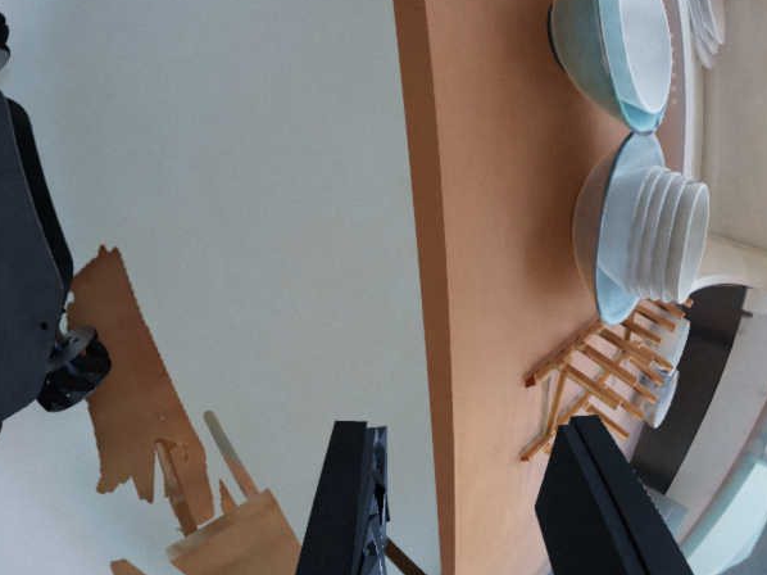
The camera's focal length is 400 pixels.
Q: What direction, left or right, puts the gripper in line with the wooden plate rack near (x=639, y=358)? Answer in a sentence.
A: With respect to the fingers, the wooden plate rack is located on the right.
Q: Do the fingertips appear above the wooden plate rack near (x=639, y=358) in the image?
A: No.
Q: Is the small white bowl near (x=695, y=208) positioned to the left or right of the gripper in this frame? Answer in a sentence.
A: Horizontally, the small white bowl near (x=695, y=208) is offset from the gripper to the right.
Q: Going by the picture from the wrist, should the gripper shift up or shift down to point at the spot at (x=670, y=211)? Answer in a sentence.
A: In the gripper's camera frame, the direction toward the spot at (x=670, y=211) is up.
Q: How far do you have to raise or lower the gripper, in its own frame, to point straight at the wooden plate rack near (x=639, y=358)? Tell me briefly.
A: Go 10.7 cm down.
